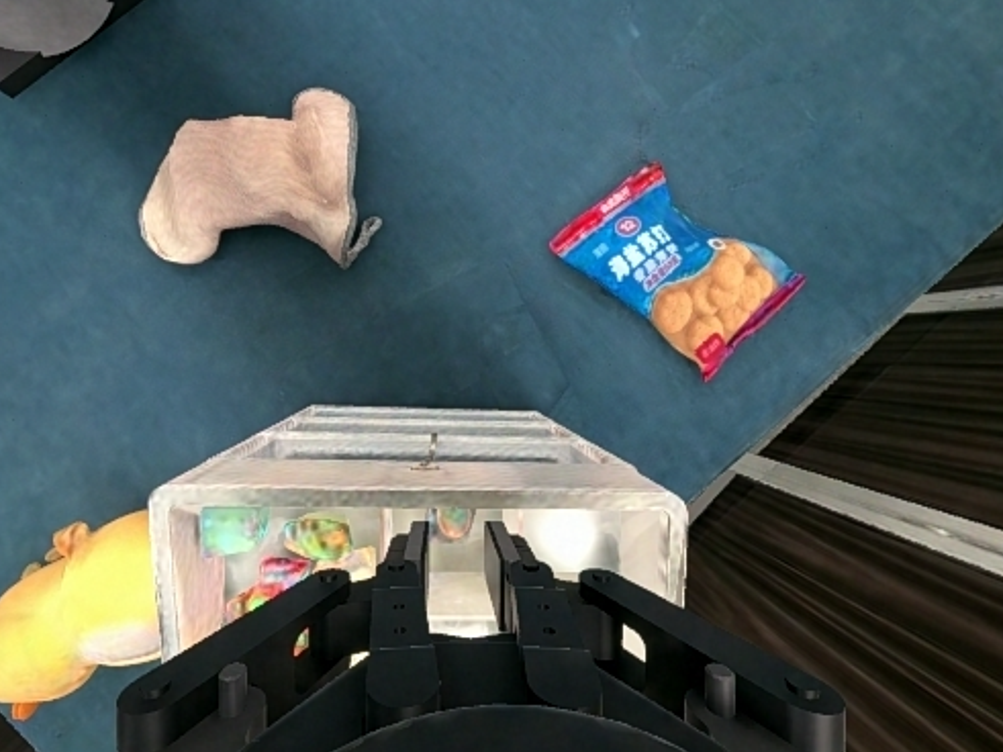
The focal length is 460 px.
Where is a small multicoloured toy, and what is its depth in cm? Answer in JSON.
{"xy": [327, 536], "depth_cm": 19.9}
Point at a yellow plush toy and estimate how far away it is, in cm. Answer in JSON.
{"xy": [109, 575], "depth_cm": 33.6}
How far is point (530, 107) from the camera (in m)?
0.423
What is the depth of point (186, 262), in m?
0.403
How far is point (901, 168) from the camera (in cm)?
43.3
